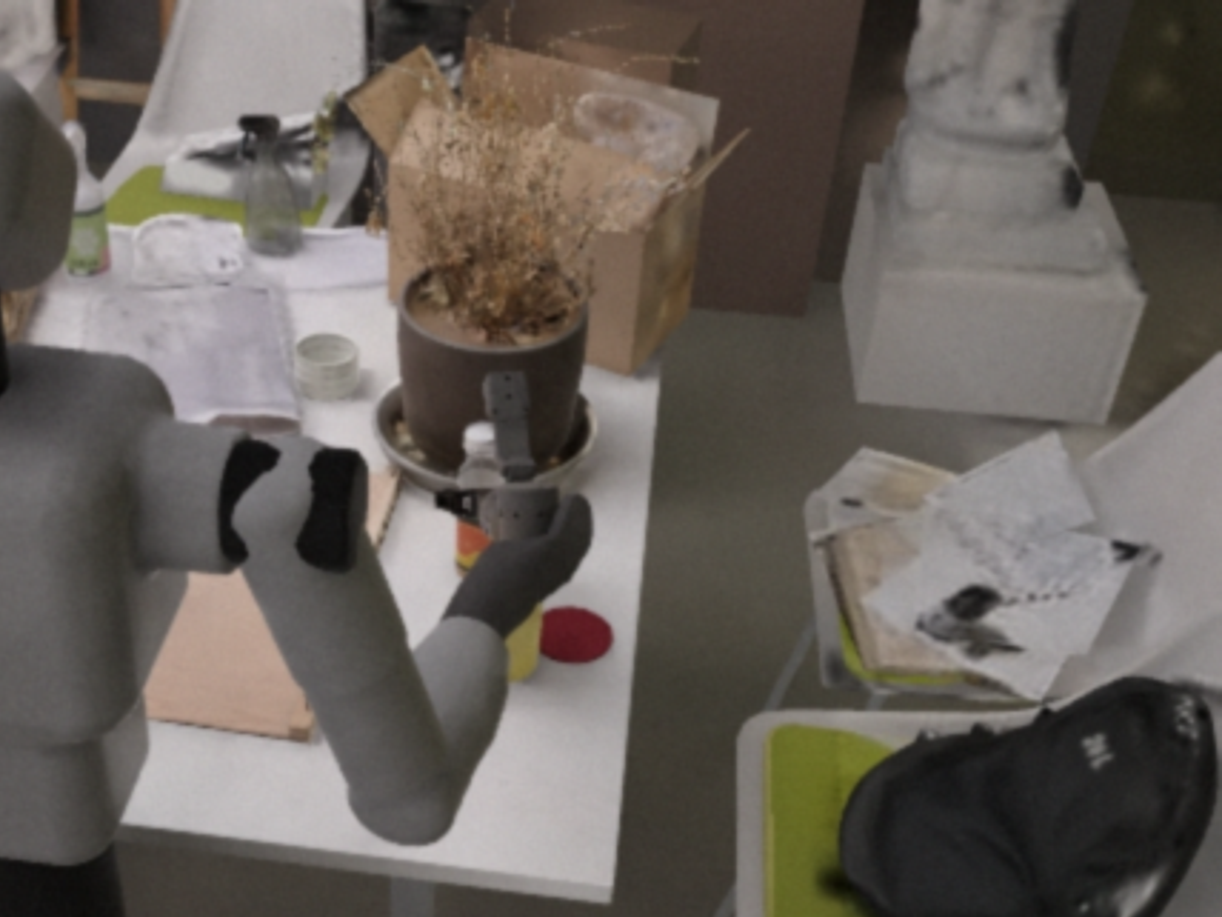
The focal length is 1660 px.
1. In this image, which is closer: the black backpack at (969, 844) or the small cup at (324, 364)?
The black backpack
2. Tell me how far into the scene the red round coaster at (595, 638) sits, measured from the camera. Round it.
1.8 m
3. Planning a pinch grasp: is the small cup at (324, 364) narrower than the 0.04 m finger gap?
No
